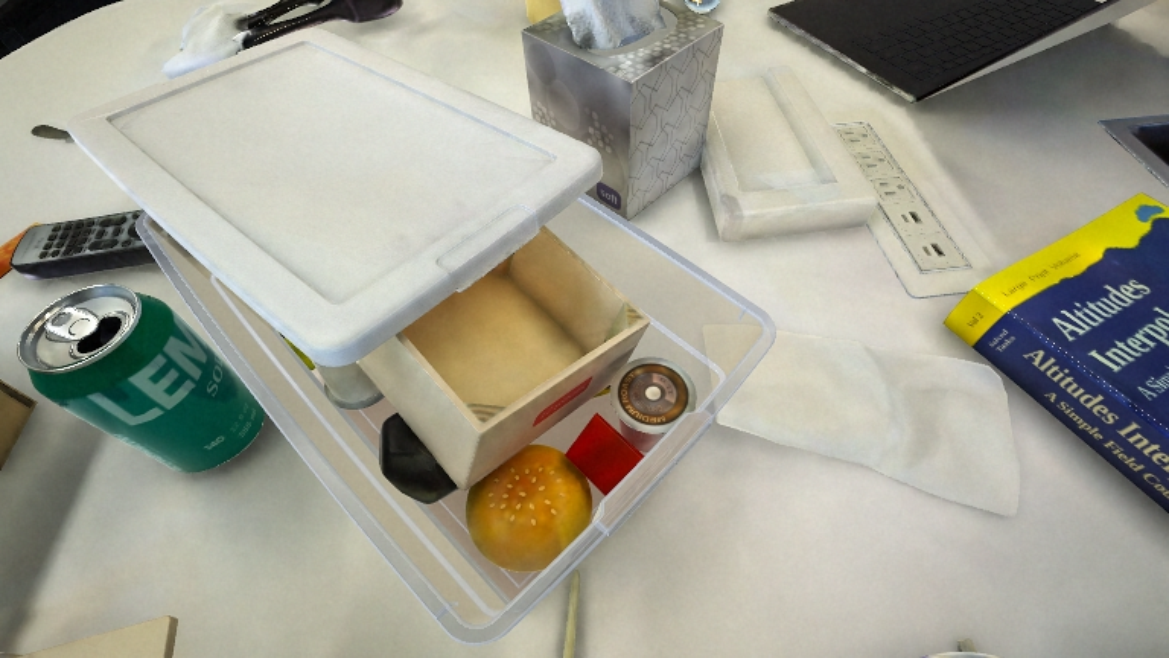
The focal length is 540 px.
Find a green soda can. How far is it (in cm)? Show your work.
Position in the image: (189, 415)
Edges: (111, 435), (178, 315)
Apparent size = √((178 - 111)² + (435 - 315)²) = 137 px
Real size ≈ 7.3 cm
Distance from the camera = focal length · real size / apparent size = 540 · 7.3 / 137 = 28.8 cm
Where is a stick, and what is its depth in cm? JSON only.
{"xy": [574, 585], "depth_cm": 29.6}
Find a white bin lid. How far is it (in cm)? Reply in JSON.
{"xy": [294, 200], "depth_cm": 31.0}
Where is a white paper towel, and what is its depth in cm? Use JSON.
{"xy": [915, 421], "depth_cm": 34.9}
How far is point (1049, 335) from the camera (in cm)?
33.8
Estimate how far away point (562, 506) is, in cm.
30.6
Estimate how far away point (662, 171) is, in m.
0.464
